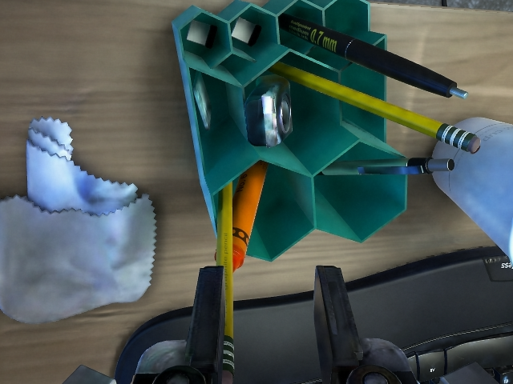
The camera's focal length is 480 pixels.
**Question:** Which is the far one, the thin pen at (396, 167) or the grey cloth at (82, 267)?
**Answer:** Comparing the grey cloth at (82, 267) and the thin pen at (396, 167), the more distant object is the grey cloth.

